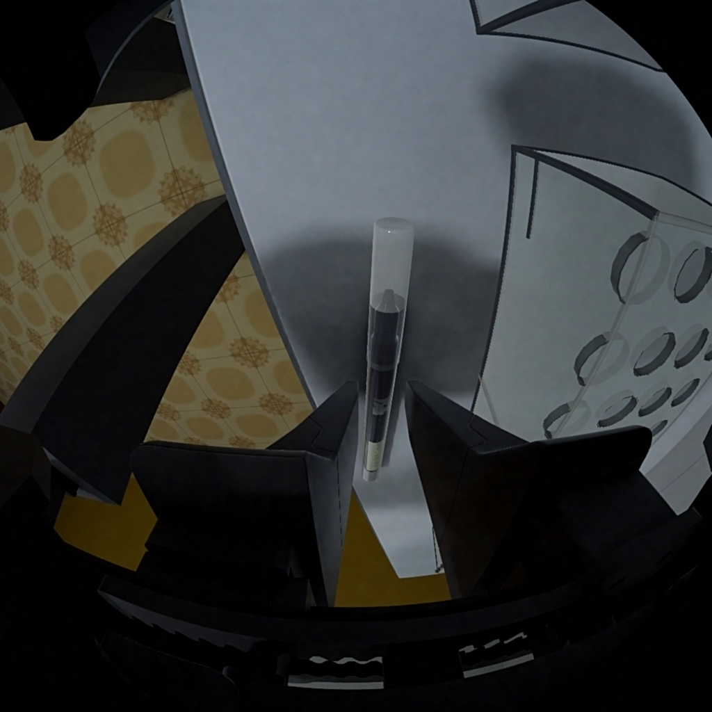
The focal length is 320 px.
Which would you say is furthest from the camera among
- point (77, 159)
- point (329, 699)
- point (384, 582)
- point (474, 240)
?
point (384, 582)

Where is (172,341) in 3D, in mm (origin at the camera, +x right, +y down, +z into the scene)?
(-276, -23, 422)

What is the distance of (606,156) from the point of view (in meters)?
0.06

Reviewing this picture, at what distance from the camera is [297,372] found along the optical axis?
0.12 metres

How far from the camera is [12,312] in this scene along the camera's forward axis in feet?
2.91

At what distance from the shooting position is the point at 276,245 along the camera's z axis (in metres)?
0.08

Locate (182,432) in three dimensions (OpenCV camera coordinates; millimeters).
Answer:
(-931, 412, 1488)

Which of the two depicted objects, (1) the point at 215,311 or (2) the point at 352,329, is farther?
(1) the point at 215,311

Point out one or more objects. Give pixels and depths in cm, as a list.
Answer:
- pen (396, 254): 7.0 cm

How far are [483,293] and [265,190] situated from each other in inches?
2.67

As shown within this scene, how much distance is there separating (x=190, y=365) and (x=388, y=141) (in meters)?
1.27

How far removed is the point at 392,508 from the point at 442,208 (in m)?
0.21

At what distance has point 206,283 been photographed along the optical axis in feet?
1.75

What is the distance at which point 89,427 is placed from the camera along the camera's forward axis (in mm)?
245

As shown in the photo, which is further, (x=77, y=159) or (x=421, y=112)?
(x=77, y=159)

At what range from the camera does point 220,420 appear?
1.40 m

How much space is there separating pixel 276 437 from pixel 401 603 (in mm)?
1144

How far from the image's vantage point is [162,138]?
0.58m
